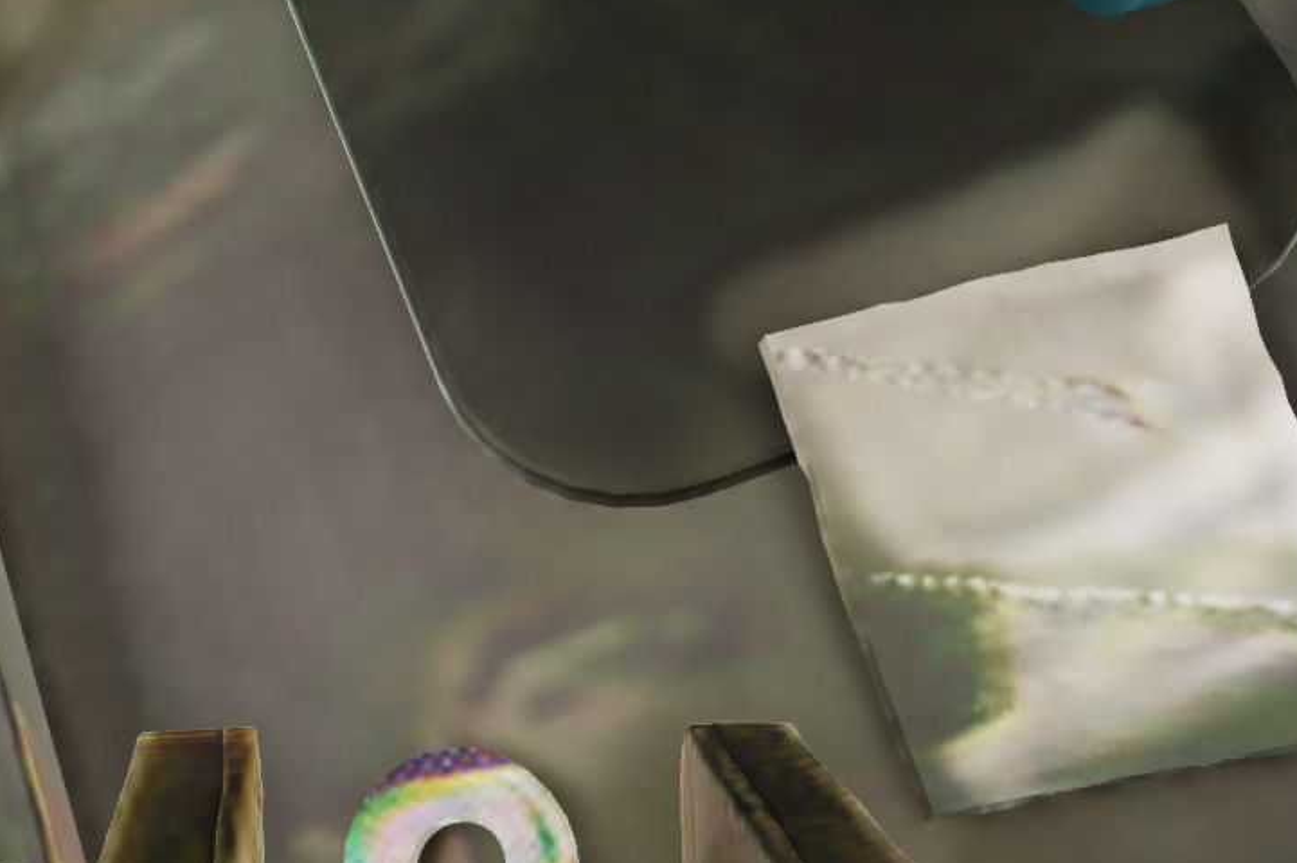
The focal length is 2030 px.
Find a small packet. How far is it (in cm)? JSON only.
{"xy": [993, 578], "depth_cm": 16.3}
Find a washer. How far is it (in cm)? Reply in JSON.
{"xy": [544, 856], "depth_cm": 15.8}
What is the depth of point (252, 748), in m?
0.12
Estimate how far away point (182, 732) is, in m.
0.13
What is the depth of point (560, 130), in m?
0.19
